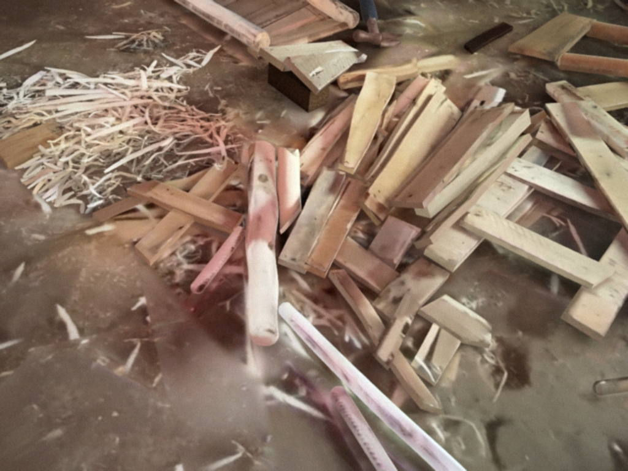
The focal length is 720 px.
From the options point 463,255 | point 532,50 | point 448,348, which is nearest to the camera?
point 448,348

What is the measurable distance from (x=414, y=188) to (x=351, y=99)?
0.961 feet

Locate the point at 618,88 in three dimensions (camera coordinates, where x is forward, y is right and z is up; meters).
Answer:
(1.477, 0.626, 0.303)

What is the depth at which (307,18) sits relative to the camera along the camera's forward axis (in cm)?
156.4

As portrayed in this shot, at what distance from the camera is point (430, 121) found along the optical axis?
1.330 meters

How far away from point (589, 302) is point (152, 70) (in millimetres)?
903

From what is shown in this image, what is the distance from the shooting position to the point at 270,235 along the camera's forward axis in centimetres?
108.1

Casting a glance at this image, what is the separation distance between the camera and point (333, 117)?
1342 mm

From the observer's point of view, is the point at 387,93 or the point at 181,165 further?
the point at 387,93

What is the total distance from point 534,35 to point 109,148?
3.178ft

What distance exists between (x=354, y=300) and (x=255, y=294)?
144 mm

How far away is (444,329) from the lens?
3.365 ft

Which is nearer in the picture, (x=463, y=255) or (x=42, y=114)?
(x=463, y=255)

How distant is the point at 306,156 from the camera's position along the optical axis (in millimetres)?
1253

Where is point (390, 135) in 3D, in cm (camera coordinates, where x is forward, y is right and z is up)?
(130.1, 13.9, 18.0)

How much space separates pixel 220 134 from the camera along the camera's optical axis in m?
1.278

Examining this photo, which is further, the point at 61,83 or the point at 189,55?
the point at 189,55

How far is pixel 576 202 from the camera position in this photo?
3.990ft

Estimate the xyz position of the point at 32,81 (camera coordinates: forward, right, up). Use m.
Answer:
(1.339, -0.524, 0.287)

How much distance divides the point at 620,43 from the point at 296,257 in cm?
101.4

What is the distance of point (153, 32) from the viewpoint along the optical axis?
1.503m

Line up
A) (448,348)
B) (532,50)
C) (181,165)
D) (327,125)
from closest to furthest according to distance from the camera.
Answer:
(448,348) → (181,165) → (327,125) → (532,50)

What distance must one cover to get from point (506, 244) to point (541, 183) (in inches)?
7.66
